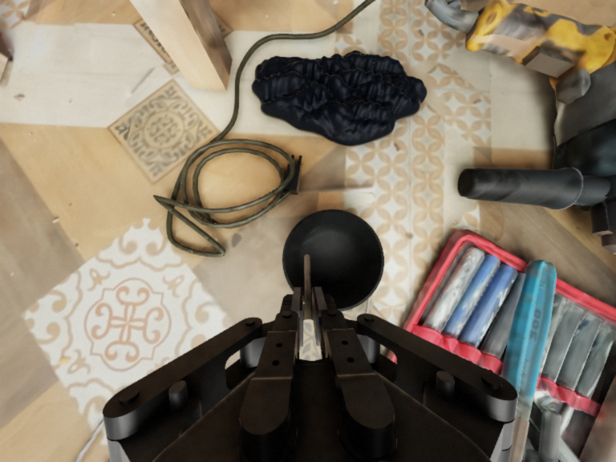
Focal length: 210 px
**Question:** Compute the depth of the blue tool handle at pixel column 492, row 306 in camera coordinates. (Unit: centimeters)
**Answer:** 22.3 cm.

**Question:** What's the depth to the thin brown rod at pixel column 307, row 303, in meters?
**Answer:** 0.155 m.

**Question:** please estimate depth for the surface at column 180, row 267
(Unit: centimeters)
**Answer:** 25.3 cm.

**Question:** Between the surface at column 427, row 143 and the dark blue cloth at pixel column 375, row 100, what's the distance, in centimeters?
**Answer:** 8.7 cm.

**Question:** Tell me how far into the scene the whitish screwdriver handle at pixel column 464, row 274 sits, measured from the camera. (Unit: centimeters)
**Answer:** 22.8 cm.

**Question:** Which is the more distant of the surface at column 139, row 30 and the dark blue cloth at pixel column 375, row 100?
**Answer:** The surface at column 139, row 30.

